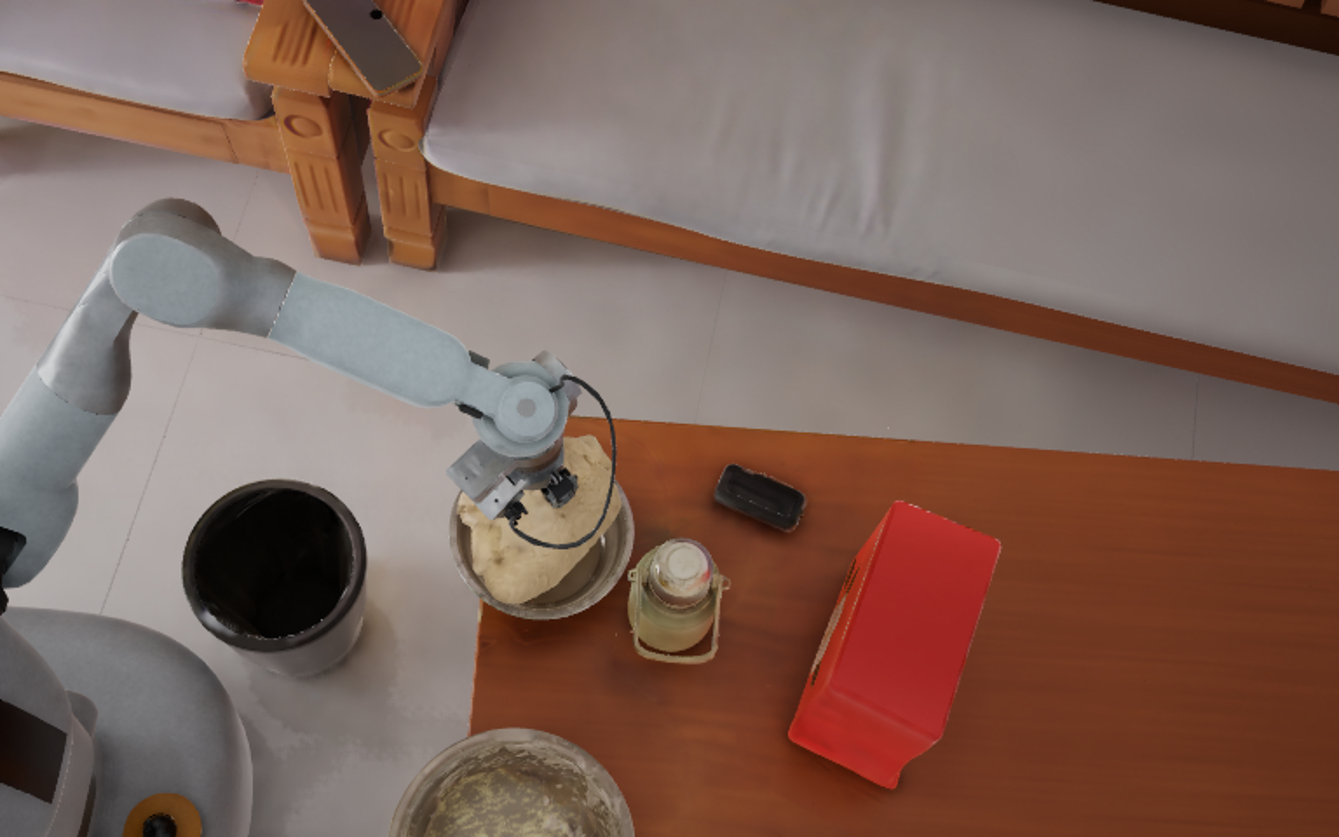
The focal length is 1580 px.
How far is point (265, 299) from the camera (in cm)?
145.7
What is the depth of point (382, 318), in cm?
147.5
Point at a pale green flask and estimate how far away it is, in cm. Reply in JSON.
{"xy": [645, 607], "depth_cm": 180.8}
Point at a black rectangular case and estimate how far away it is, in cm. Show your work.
Pixel: (755, 503)
Edge pixels: (720, 479), (803, 515)
Apparent size = sqrt((803 - 720)^2 + (515 - 479)^2) = 90 px
True size ≈ 11.2 cm
Depth = focal length * true size / apparent size = 1580 * 11.2 / 90 = 196.6 cm
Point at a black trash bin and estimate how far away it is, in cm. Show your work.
Pixel: (288, 604)
Edge pixels: (274, 477), (274, 671)
Apparent size = 671 - 477 = 194 px
True size ≈ 26.6 cm
Depth = focal length * true size / apparent size = 1580 * 26.6 / 194 = 216.6 cm
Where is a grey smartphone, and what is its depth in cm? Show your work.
Pixel: (396, 65)
Edge pixels: (341, 55), (388, 19)
Apparent size = sqrt((388 - 341)^2 + (55 - 19)^2) = 59 px
True size ≈ 8.0 cm
Depth = focal length * true size / apparent size = 1580 * 8.0 / 59 = 214.2 cm
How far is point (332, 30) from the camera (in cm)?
205.6
